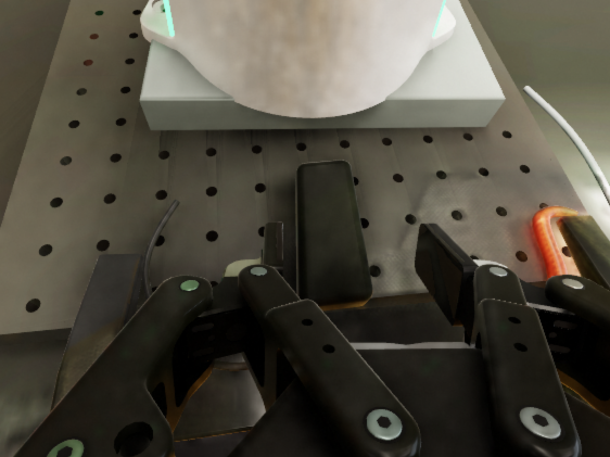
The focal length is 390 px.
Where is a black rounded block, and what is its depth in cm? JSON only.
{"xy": [334, 268], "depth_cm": 16.8}
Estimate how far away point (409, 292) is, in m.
0.181
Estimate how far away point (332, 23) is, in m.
0.168
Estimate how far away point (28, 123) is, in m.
0.243
